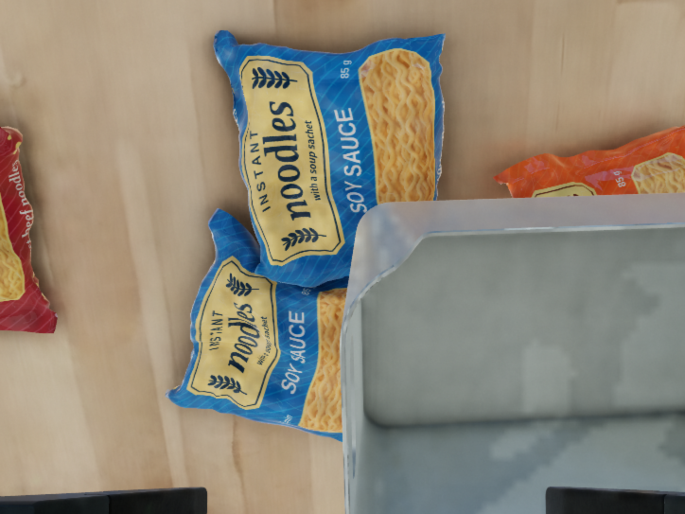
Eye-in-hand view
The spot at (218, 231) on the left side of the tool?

Yes.

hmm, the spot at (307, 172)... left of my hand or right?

Left, judging by the image.

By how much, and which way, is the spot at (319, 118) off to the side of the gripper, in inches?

For the spot at (319, 118): 1.0 in left.

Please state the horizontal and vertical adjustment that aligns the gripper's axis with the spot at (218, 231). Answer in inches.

Move 3.3 in left and 2.6 in up.

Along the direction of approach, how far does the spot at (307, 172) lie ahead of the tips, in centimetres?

About 16.5 cm.

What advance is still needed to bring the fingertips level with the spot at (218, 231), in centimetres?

The spot at (218, 231): 18.2 cm.

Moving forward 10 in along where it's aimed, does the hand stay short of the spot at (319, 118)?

No.

